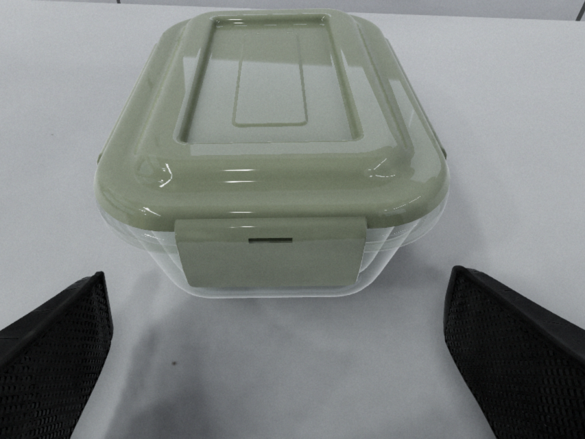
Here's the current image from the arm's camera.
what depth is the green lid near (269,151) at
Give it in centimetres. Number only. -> 11
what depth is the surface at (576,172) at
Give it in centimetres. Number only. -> 20
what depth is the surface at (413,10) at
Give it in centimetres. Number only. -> 36
